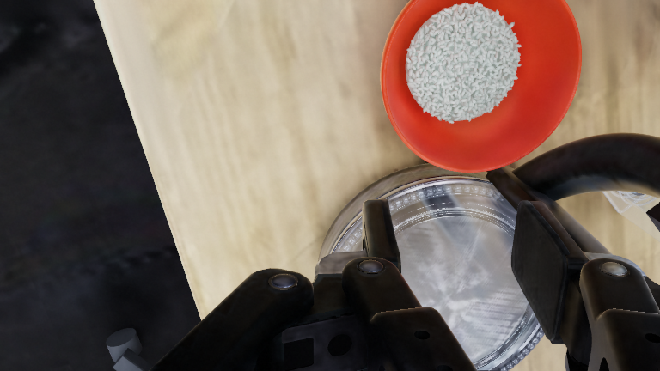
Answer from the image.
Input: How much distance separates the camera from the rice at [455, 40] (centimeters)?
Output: 34
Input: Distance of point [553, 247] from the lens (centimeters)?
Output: 14
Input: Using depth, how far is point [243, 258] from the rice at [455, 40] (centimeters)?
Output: 19
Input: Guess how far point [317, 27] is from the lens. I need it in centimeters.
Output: 35
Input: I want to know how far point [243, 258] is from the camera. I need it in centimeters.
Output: 40
